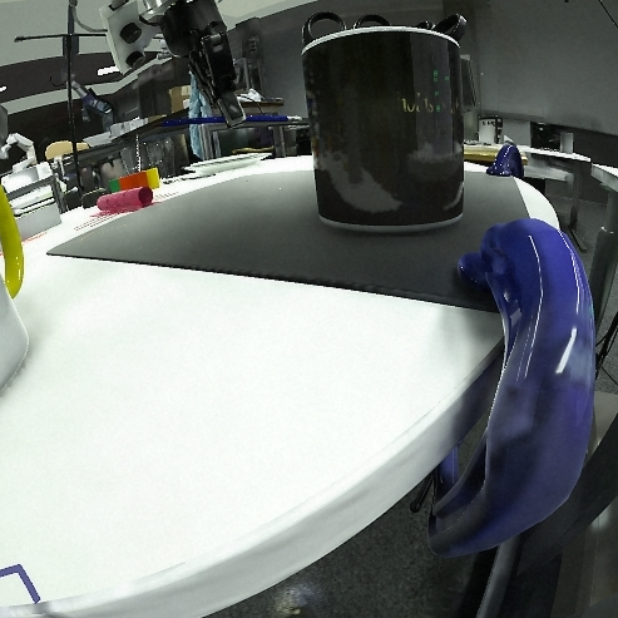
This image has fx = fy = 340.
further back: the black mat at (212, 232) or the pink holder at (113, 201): the pink holder
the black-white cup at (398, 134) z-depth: 13.4 cm
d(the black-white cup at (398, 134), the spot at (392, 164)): 1.4 cm
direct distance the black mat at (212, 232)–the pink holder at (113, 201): 35.1 cm
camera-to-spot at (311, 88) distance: 14.6 cm
